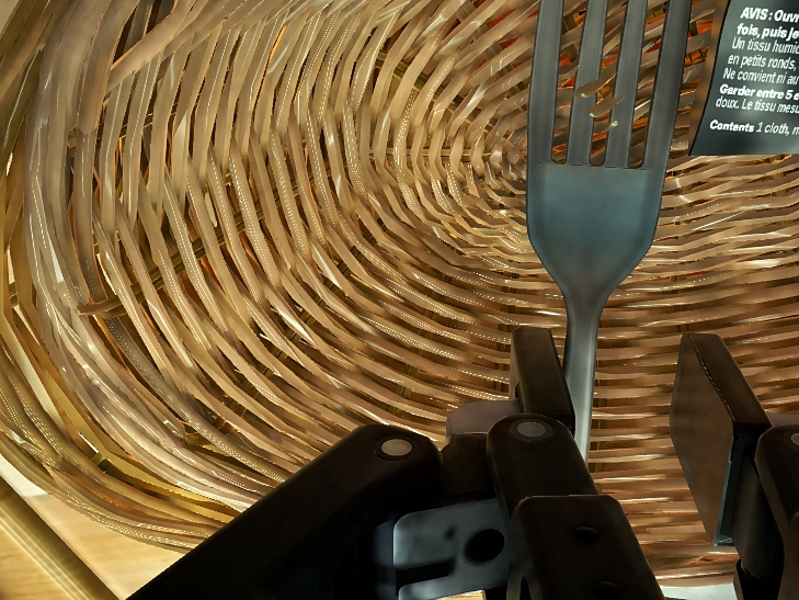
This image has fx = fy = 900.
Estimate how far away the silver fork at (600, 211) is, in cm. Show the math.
Actual span ~ 2.4 cm
Edges: (525, 202), (658, 219)
Span in pixels = sqrt((658 - 525)**2 + (219 - 202)**2) = 134 px
Distance = focal length * actual span / span in pixels = 900 * 2.4 / 134 = 16.1 cm
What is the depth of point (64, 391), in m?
0.149
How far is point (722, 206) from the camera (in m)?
0.172
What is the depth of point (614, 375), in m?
0.191
